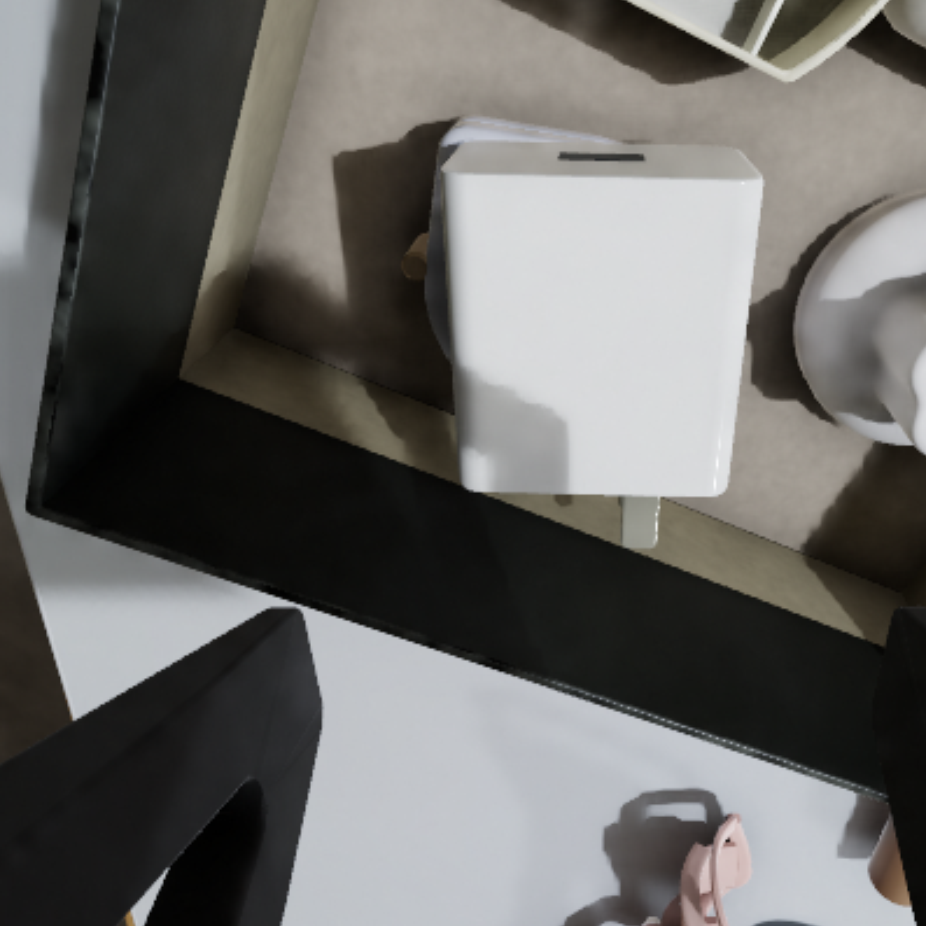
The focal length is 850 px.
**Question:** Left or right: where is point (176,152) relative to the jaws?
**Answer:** left

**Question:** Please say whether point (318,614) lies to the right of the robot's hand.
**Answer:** no

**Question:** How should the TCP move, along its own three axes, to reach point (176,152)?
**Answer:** left by 2.1 inches, up by 1.4 inches, forward by 2.1 inches

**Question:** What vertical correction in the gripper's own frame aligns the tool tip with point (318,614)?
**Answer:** down by 3.1 inches

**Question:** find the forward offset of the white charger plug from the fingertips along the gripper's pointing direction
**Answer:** ~2.1 inches

